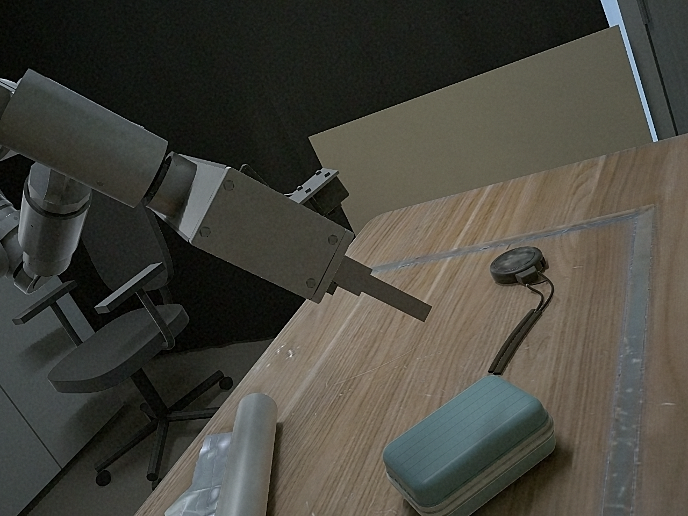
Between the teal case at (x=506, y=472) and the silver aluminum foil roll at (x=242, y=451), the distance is 24.8 cm.
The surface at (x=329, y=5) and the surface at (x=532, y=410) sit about 198.5 cm from each other.
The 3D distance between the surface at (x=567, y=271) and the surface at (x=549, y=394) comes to 20.7 cm.
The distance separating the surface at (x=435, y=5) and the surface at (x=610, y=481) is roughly 187.1 cm.
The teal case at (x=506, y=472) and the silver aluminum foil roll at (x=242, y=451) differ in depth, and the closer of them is the teal case.
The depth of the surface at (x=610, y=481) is 47.1 cm.
